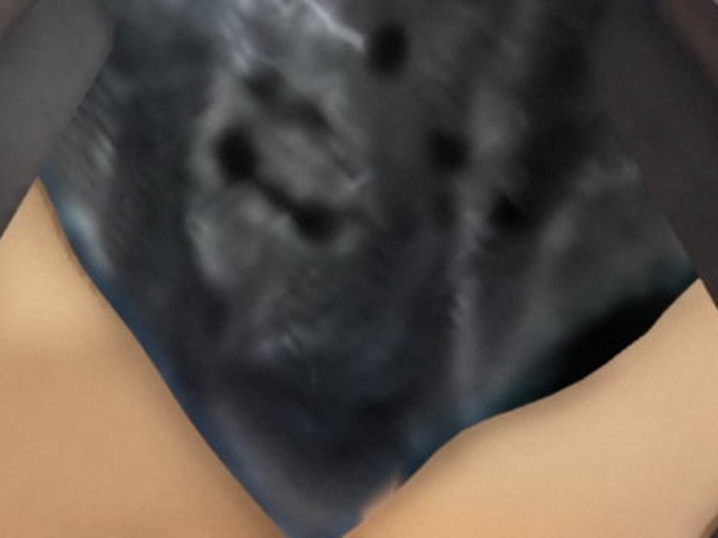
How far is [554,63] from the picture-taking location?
106 millimetres

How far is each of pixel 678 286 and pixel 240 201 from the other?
60mm

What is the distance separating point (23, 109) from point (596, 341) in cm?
7.7

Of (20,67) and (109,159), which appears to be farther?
(109,159)

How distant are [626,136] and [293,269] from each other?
4.1cm

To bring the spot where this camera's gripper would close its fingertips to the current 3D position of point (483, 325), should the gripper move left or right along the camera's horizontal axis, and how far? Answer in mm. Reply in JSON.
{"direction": "right", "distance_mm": 18}

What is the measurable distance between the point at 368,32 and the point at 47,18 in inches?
1.49

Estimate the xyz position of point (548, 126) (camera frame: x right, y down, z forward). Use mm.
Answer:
(23, -17, 105)

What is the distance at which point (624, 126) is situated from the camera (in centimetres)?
9.2

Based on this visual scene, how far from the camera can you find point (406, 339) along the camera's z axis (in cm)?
10.9

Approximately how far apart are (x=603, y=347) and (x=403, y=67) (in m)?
0.05

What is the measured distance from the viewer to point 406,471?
0.12 metres

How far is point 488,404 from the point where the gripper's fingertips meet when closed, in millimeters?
64

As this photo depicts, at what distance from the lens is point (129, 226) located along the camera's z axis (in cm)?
11.1

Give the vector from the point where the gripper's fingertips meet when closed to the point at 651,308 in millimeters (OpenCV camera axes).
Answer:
(41, 48, 4)

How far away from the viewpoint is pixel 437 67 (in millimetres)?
105

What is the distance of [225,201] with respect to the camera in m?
0.10

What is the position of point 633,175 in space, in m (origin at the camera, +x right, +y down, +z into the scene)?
(0.035, -0.012, 0.109)

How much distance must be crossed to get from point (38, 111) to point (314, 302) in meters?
0.04

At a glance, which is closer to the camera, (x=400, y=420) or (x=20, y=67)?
(x=20, y=67)

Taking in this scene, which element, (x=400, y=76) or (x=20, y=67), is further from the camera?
(x=400, y=76)

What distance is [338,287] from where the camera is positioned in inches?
4.14

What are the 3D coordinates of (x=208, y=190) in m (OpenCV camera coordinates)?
(-0.018, -0.010, 0.104)

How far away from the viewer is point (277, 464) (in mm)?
113
